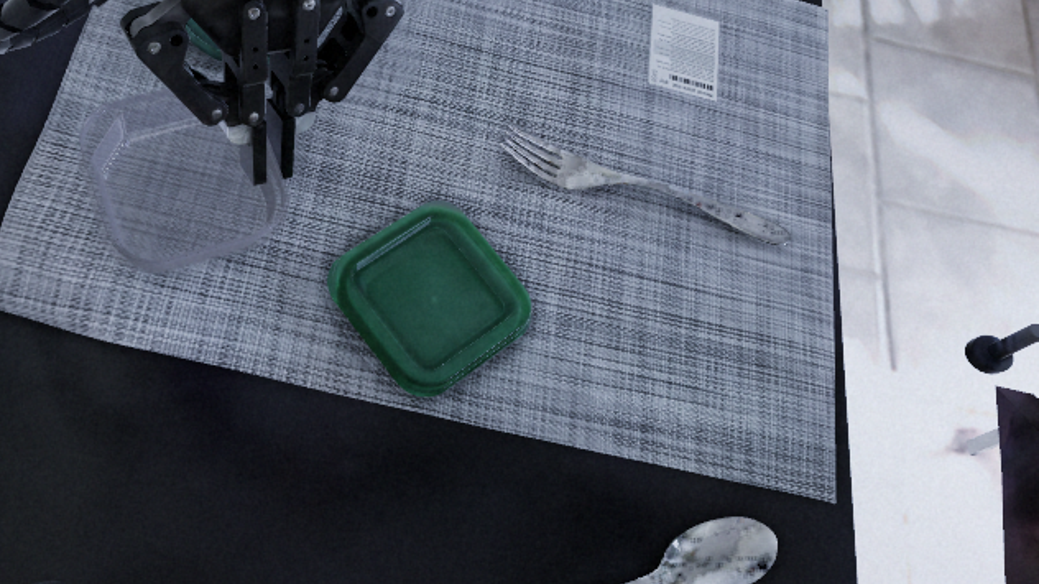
[request] Determine whether the green square lid @ (401, 277) is wider than 0.063 metres. True or false?
[reply] true
[request] How much distance separates the camera from the green square lid @ (401, 277)?
[reply] about 0.564 metres
[request] Now determine: the silver spoon or the silver fork, which is farther from the camera?
[reply] the silver fork
